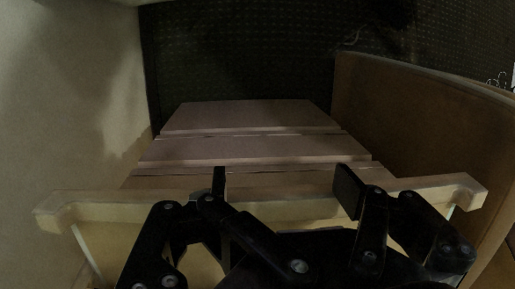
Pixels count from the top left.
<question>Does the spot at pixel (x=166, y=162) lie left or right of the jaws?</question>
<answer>Should be left.</answer>
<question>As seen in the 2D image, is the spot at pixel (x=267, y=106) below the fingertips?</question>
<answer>No.</answer>
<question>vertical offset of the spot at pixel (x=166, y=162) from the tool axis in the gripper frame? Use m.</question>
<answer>Move 0.080 meters down.</answer>
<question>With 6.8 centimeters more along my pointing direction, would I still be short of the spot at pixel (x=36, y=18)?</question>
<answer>Yes.</answer>
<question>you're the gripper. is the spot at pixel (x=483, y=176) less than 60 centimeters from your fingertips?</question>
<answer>Yes.</answer>
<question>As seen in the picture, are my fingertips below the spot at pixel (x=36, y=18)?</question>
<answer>Yes.</answer>
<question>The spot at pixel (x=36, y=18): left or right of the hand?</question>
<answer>That's left.</answer>
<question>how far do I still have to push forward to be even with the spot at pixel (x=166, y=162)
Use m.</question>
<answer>That'd be 0.199 meters.</answer>
